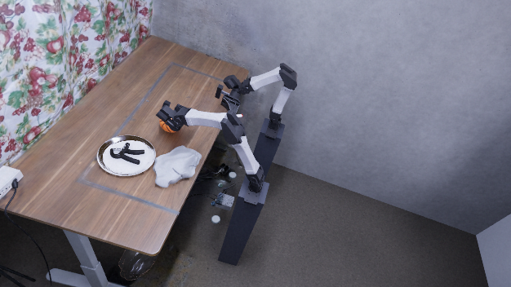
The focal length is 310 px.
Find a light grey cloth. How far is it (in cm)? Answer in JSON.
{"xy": [177, 165], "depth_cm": 152.9}
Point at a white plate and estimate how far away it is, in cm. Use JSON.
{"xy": [115, 164], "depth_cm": 151.0}
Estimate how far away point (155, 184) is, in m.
1.51
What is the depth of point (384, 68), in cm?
208.8
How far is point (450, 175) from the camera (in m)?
2.65
